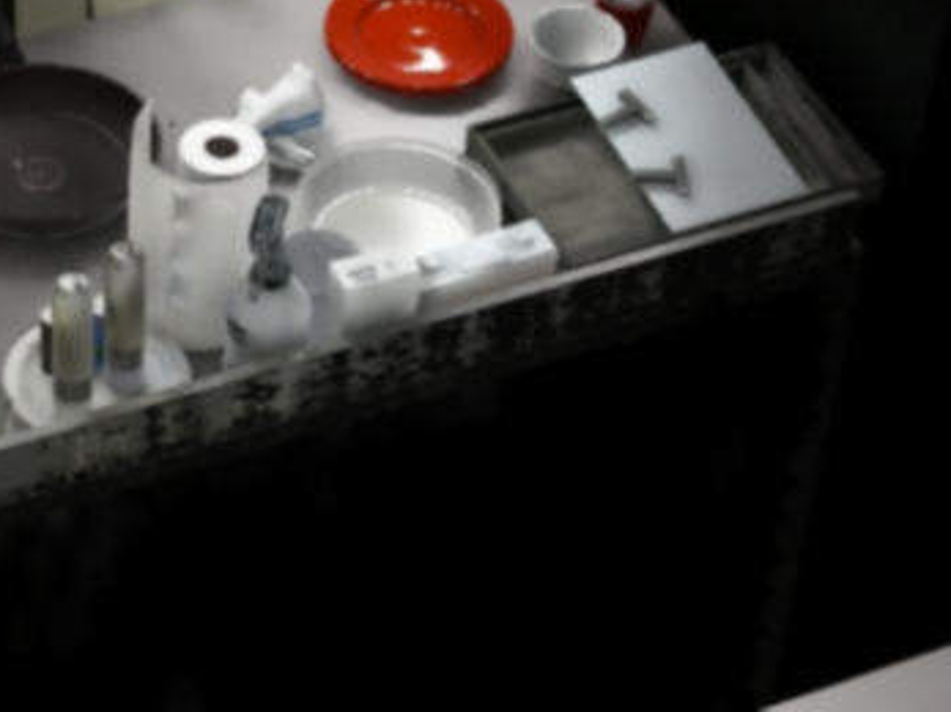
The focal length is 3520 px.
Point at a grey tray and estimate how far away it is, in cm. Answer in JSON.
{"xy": [579, 176], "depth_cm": 457.1}
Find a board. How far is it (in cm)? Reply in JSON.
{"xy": [733, 160], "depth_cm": 458.2}
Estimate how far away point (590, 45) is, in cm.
480.9
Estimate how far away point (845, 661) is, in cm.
527.6
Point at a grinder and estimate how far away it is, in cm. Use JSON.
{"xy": [116, 275], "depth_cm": 418.9}
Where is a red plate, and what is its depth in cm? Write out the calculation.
Pixel: (442, 23)
Opposite edges: (326, 28), (515, 28)
Apparent size = 515 - 326 = 189 px
Actual size: about 25.9 cm
Depth = focal length * actual size / apparent size = 3520 * 25.9 / 189 = 482.4 cm
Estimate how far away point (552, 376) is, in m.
4.729
